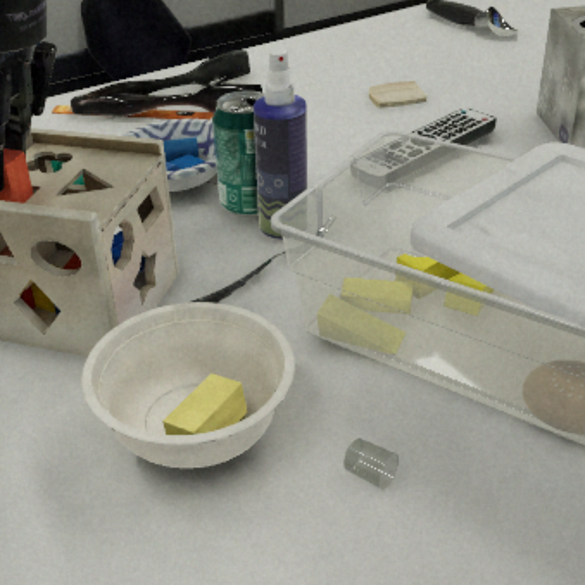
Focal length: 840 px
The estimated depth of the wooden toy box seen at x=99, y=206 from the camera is 0.659 m.
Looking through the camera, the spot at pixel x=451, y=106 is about 1.103 m away.
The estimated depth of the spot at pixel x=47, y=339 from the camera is 0.709 m.
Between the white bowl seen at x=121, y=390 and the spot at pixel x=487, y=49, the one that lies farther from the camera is the spot at pixel x=487, y=49.
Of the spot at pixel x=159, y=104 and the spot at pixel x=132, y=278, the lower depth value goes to the spot at pixel x=132, y=278.
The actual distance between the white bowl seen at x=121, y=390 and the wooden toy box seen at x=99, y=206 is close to 0.148 m.
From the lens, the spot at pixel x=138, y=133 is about 0.990 m away.
